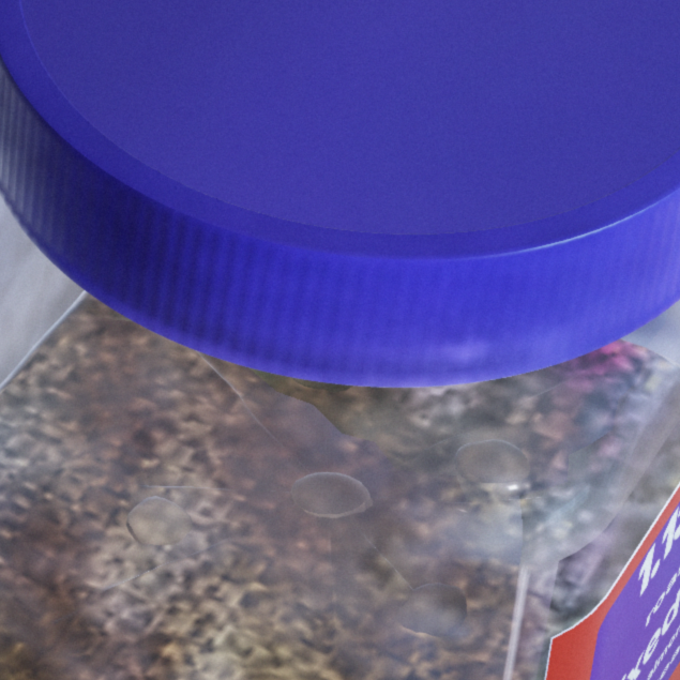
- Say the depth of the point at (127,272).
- 594 mm.
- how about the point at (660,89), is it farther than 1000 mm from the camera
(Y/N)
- N.
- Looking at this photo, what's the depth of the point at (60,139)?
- 591 mm.
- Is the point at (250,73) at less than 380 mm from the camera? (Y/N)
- N.
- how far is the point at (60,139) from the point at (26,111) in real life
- 9 mm.
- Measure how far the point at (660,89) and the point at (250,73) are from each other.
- 58 mm.
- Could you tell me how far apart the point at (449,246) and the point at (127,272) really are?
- 47 mm.
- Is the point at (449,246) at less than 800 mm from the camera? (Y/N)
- Y.
